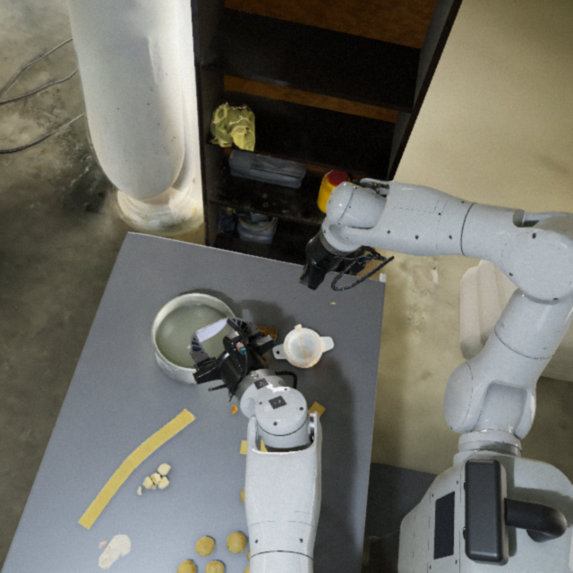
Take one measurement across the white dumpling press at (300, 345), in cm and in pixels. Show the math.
True size: about 9.1 cm
Opposite edges: (288, 333), (317, 361)
Apparent size = sqrt((317 - 288)^2 + (361 - 333)^2) = 40 px
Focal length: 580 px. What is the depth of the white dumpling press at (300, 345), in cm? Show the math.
Depth = focal length * true size / apparent size = 580 * 9.1 / 40 = 131.9 cm
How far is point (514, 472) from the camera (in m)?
0.820
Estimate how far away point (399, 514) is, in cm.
202.5
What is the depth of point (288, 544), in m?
0.723
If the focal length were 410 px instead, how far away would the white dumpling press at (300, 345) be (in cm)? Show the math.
Depth = focal length * true size / apparent size = 410 * 9.1 / 40 = 93.3 cm
